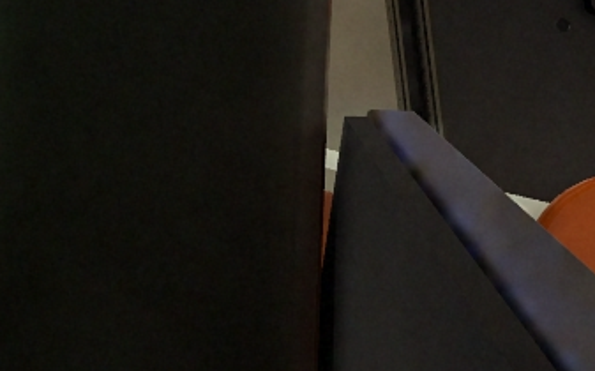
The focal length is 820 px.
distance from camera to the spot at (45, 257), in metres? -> Close to 0.066m.
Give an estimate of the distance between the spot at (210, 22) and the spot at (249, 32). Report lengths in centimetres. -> About 0.3cm.
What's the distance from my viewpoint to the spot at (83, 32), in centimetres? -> Roughly 6.8cm from the viewpoint.
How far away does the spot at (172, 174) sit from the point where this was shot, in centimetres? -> Roughly 6.9cm.
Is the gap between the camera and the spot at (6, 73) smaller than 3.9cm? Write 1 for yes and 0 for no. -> 0
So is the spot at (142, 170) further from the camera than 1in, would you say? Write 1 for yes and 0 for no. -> 1
